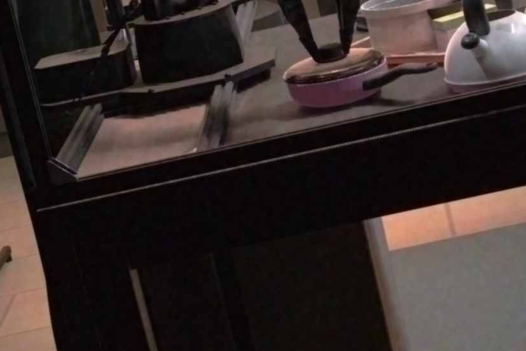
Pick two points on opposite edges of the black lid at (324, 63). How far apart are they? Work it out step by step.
Physical size: about 10.7 cm
Edges: (285, 71), (380, 52)
Apparent size = sqrt((380 - 285)^2 + (71 - 52)^2) = 97 px
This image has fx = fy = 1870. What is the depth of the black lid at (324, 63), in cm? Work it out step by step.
Distance from the camera = focal length * physical size / apparent size = 1870 * 10.7 / 97 = 206.3 cm
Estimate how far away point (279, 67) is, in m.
2.339
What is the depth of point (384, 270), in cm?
292.7
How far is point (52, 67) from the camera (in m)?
2.274
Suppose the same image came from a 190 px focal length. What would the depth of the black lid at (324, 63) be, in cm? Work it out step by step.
Distance from the camera = focal length * physical size / apparent size = 190 * 10.7 / 97 = 21.0 cm
